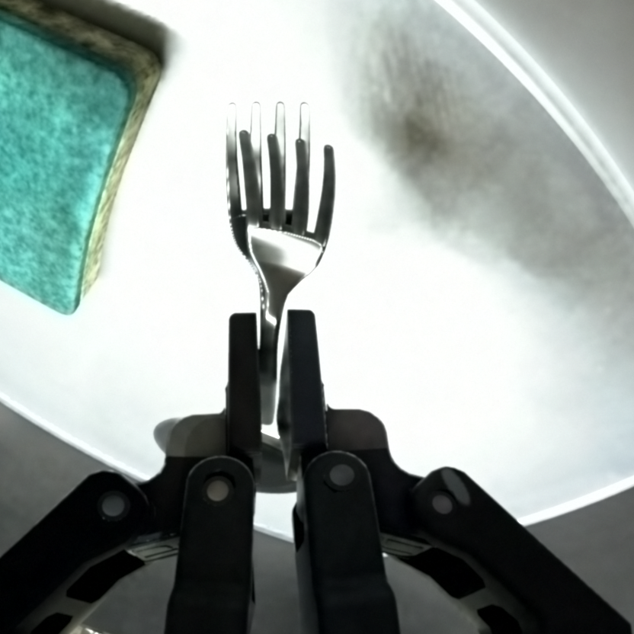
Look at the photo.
Operator: How far from the camera would you say the sponge at (x=6, y=130) is?
(A) 91 mm
(B) 52 mm
Robot: A
Operator: Range to the fork at (x=275, y=266)?
(A) 84 mm
(B) 180 mm
Robot: A
Operator: Would the point at (x=194, y=209) be more than 80 mm from the camera in this shot?
(A) No
(B) Yes
Robot: B
Operator: Between the point at (x=42, y=288) and the point at (x=398, y=593), which is further from where the shot was taken?
(A) the point at (x=42, y=288)
(B) the point at (x=398, y=593)
Robot: B
Operator: I'd like the distance from the camera to the point at (x=50, y=178).
(A) 55 mm
(B) 102 mm
(C) 16 mm
(D) 29 mm
Robot: B
Operator: Find the depth of the point at (x=400, y=172).
(A) 941 mm
(B) 464 mm
(C) 229 mm
(D) 113 mm
Robot: D
